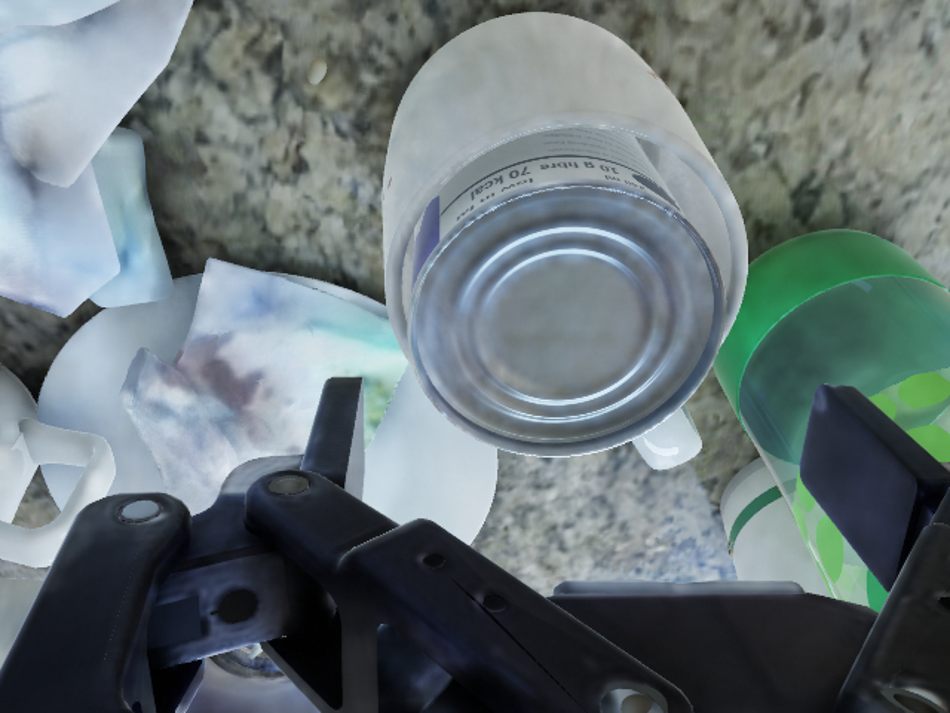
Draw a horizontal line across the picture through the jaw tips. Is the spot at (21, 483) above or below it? below
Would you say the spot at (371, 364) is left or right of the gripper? left
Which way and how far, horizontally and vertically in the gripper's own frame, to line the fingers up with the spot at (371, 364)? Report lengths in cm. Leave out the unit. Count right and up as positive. [-5.6, -5.4]
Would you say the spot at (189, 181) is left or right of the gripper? left
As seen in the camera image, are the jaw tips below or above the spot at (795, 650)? above
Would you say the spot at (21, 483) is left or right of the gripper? left
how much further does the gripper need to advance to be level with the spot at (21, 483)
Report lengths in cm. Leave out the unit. 12.4
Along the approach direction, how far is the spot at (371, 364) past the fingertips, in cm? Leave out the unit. 14.0
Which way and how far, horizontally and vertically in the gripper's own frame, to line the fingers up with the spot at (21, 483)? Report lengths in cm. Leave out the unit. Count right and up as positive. [-19.2, -9.4]
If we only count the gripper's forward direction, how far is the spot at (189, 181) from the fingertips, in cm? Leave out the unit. 14.1
